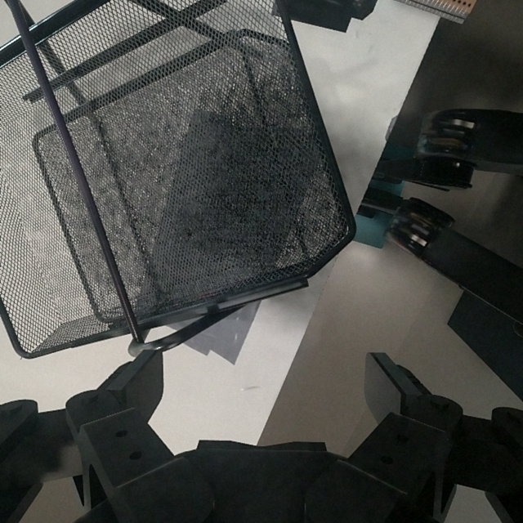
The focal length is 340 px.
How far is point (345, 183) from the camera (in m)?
0.448
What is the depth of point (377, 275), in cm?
117.2
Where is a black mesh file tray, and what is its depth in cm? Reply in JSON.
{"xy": [135, 325], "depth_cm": 26.5}
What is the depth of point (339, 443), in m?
1.286
